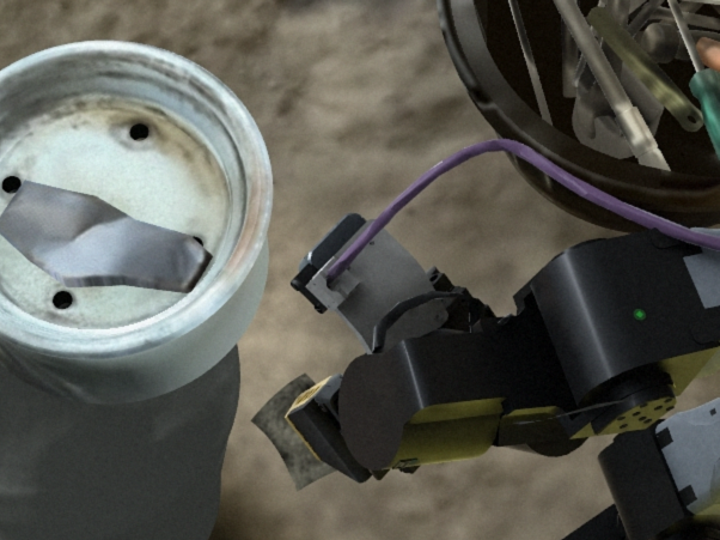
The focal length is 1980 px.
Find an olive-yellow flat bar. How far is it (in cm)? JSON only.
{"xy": [598, 17], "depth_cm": 142.4}
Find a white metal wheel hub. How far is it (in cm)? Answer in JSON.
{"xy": [6, 135], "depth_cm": 117.9}
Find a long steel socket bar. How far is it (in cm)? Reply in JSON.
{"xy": [592, 49], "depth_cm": 137.9}
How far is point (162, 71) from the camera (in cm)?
116.9
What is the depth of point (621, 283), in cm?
93.1
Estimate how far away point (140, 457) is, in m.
1.176
